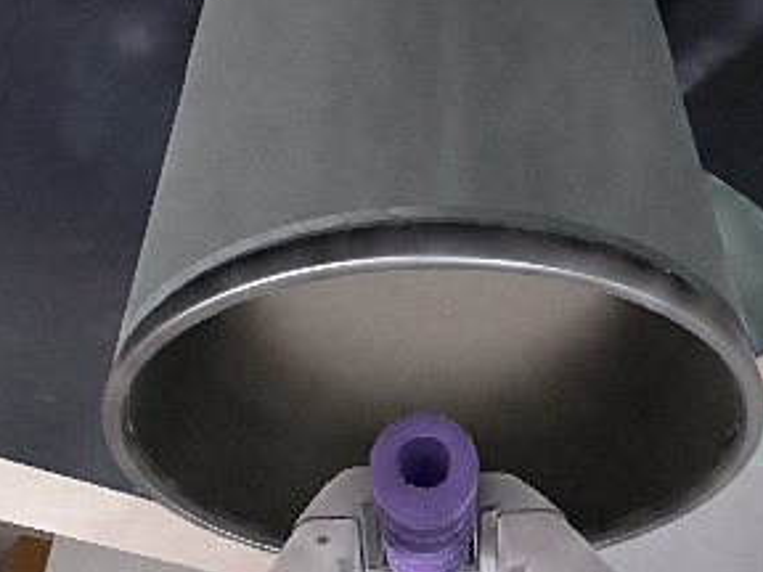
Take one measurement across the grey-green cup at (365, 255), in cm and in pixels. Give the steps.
Real span ≈ 8.5 cm
Edge pixels: (103, 401), (677, 84)
Apparent span = √((677 − 103)² + (401 − 84)²) = 656 px
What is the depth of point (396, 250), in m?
0.083
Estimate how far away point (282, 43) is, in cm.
11.1
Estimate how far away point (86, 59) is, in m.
0.181
